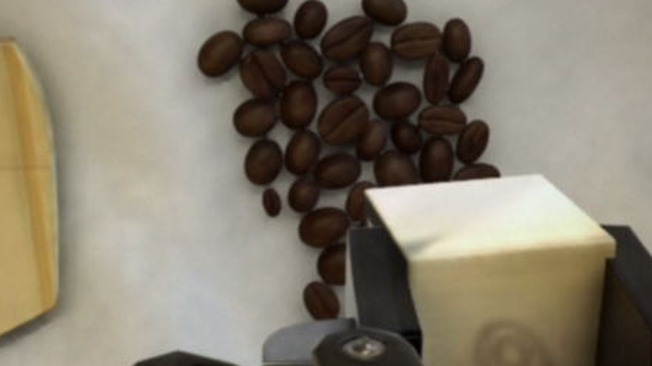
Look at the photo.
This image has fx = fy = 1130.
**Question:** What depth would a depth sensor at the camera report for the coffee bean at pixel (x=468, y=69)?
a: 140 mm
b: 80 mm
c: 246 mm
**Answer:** c

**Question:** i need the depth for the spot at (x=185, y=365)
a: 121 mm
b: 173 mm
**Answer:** a

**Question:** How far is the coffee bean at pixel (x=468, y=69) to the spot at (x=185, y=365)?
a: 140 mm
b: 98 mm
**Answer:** a

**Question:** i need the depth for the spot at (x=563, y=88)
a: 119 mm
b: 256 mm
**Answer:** b

